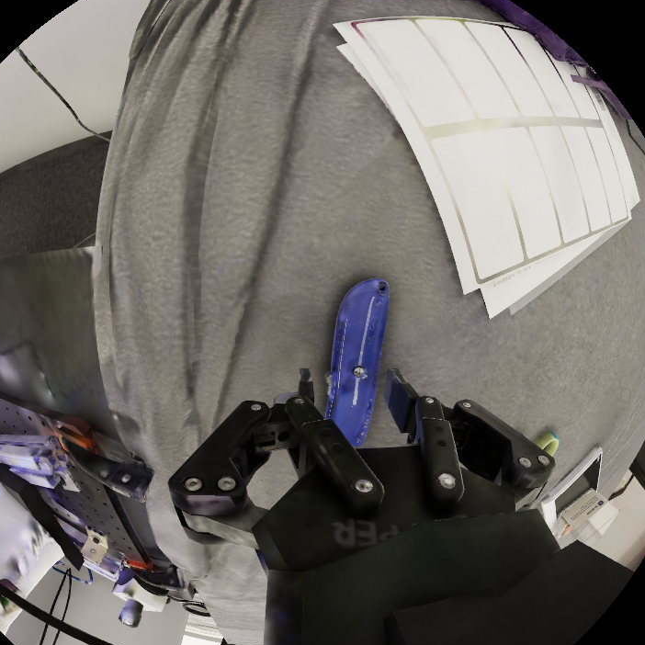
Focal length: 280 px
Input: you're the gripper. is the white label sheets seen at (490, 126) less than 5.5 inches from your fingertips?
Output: no
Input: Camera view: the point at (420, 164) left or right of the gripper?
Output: To bring the tool in line with the point at (420, 164), nudge it right.
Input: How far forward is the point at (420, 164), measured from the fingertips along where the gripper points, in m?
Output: Measured along the approach axis, the fingertips are short of the point at (420, 164) by 0.011 metres.
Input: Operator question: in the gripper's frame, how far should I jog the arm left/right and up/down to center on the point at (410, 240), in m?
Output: Aligning the claw with the point at (410, 240) in the gripper's frame takes 0.041 metres right and 0.087 metres up.
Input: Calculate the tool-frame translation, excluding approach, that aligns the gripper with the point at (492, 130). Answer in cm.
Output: Aligning the claw with the point at (492, 130) in the gripper's frame takes 10.4 centimetres right and 17.9 centimetres up.
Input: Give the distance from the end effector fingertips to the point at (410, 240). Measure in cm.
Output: Measured from the fingertips, the point at (410, 240) is 9.9 centimetres away.
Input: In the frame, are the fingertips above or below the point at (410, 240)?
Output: In the frame, the fingertips are below the point at (410, 240).
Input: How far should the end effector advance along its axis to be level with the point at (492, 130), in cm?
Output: Only counting the approach direction, the point at (492, 130) is forward of the fingertip plane by 1.1 centimetres.
